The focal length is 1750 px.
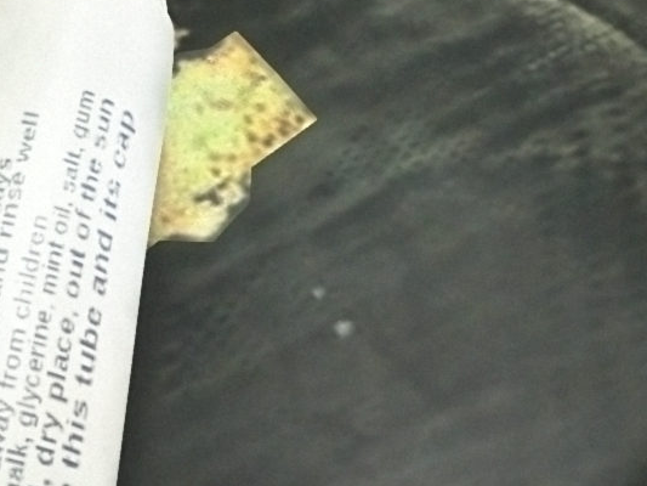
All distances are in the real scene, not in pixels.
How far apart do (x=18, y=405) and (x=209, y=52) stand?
0.304ft

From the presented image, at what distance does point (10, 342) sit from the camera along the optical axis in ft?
0.80

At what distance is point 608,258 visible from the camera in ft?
0.99

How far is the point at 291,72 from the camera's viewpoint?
31.1cm

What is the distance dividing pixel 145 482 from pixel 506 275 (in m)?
0.07

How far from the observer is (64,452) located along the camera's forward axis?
24.1 centimetres

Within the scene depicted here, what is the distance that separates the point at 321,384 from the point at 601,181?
0.07m

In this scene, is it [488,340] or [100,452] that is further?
[488,340]

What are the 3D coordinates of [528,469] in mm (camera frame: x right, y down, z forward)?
(32, 36, 277)

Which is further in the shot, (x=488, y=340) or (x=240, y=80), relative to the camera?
(x=240, y=80)

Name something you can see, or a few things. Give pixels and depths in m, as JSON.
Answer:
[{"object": "white tube", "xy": [61, 169], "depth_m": 0.255}]

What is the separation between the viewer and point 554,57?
1.062 ft

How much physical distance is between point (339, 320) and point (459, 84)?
0.184ft

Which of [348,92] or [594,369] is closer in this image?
[594,369]

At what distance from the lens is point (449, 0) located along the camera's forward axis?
32.7cm

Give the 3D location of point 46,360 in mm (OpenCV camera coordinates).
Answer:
(-39, 16, 244)

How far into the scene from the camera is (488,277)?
295mm

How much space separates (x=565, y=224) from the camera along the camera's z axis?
30.4 cm
